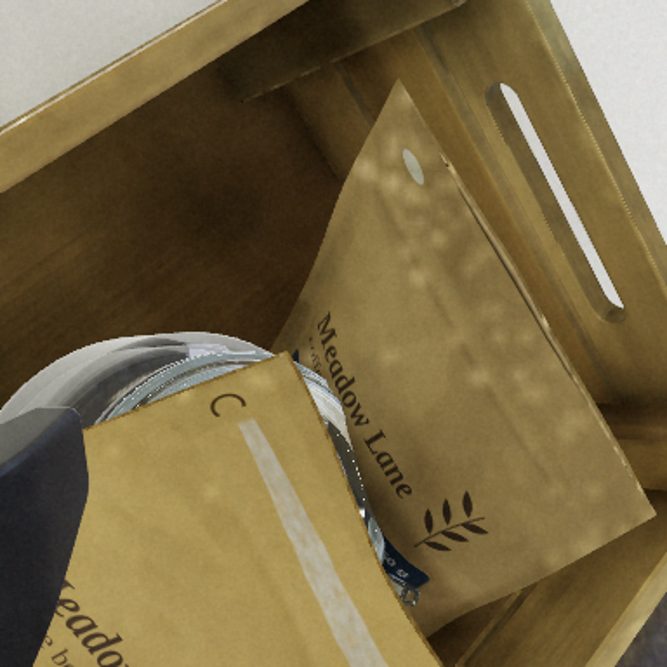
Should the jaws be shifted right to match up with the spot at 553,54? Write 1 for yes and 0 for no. 1
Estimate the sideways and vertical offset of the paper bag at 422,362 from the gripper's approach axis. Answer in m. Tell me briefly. Shift 0.007 m left and 0.064 m down.
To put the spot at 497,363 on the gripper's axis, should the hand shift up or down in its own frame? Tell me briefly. Shift down.
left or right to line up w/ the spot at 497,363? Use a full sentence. Horizontally, the spot at 497,363 is offset from the gripper to the right.
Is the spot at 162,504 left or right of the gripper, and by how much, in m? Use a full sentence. The left/right gap between the gripper fingers and the spot at 162,504 measures 0.066 m left.
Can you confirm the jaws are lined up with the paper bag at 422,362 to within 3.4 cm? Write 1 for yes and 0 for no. 0
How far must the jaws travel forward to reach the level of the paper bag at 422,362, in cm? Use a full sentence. The axial distance from the jaws to the paper bag at 422,362 is 16.0 cm.
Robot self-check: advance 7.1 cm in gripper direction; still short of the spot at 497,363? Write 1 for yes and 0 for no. 1
